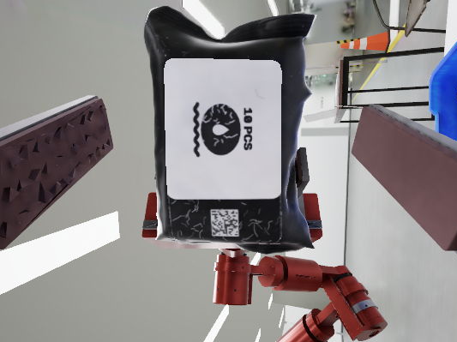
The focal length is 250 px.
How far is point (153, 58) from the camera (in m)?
0.116
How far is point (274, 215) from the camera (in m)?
0.118
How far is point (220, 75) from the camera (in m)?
0.114
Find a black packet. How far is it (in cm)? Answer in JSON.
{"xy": [238, 75], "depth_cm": 11.4}
